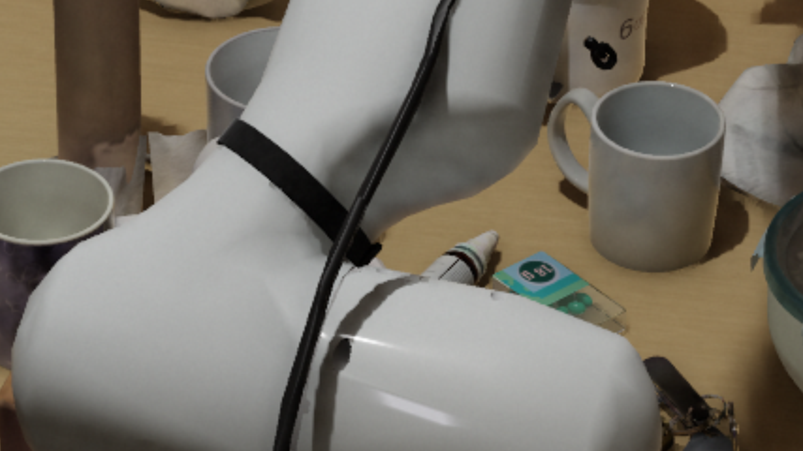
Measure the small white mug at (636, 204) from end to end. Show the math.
Actual span ~ 10.8 cm
Edge pixels: (636, 83), (636, 270)
Span in pixels = 270 - 83 = 187 px
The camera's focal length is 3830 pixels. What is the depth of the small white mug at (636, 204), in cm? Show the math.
Distance from the camera = focal length * actual span / span in pixels = 3830 * 10.8 / 187 = 221.2 cm
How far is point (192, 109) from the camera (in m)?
2.314
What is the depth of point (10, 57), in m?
2.351
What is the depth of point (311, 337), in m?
1.424
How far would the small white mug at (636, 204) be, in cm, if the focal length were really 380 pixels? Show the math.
Distance from the camera = focal length * actual span / span in pixels = 380 * 10.8 / 187 = 21.9 cm
